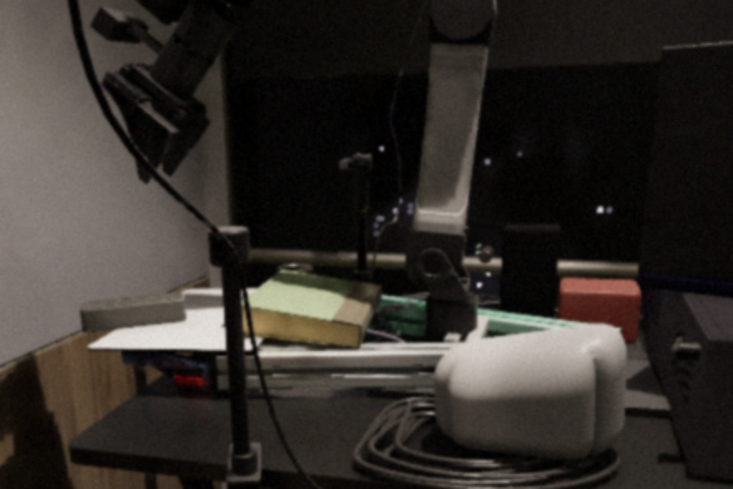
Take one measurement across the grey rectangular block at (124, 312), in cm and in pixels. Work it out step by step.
Real size ≈ 12.4 cm
Endpoints: (81, 317), (184, 306)
Size in the image = √((184 − 81)² + (317 − 306)²) = 104 px
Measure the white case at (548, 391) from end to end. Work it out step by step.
Real size ≈ 15.5 cm
Endpoints: (433, 391), (624, 391)
Size in the image = 624 − 433 = 191 px
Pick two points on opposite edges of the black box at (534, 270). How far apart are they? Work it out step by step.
Real size ≈ 6.6 cm
Endpoints: (502, 269), (556, 272)
Size in the image = √((556 − 502)² + (272 − 269)²) = 54 px
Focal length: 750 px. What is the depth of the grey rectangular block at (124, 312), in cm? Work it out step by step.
Depth = focal length × real size / size in the image = 750 × 12.4 / 104 = 89.4 cm
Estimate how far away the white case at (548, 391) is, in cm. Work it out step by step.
Depth = focal length × real size / size in the image = 750 × 15.5 / 191 = 60.9 cm
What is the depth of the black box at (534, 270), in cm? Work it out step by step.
Depth = focal length × real size / size in the image = 750 × 6.6 / 54 = 91.7 cm
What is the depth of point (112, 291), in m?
1.410
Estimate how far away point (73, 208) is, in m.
1.280
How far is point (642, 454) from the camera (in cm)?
66.1
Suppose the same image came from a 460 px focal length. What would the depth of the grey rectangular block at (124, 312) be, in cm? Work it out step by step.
Depth = focal length × real size / size in the image = 460 × 12.4 / 104 = 54.8 cm
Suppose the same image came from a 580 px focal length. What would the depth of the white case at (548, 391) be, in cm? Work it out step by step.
Depth = focal length × real size / size in the image = 580 × 15.5 / 191 = 47.1 cm
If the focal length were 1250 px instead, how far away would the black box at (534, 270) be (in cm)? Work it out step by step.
Depth = focal length × real size / size in the image = 1250 × 6.6 / 54 = 152.8 cm
